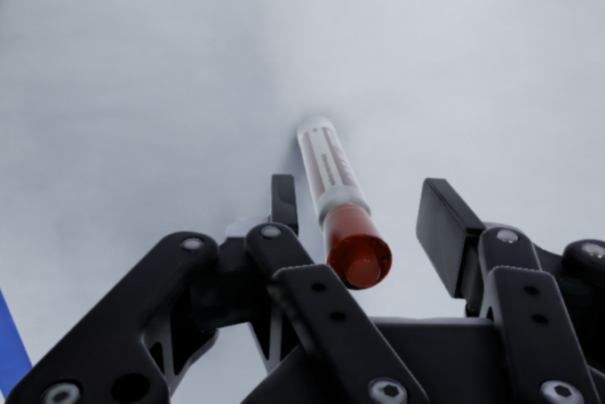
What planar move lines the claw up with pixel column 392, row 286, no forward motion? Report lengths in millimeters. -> 39 mm right / 92 mm down
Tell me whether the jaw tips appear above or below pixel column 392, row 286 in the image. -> above
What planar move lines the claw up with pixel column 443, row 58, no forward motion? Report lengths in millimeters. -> 52 mm right / 32 mm up
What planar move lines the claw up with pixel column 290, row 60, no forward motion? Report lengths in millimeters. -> 18 mm left / 31 mm up
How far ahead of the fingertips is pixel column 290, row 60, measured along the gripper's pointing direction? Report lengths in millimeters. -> 81 mm
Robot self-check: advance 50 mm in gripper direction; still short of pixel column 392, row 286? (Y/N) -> Y
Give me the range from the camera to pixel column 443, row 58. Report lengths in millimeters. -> 238 mm
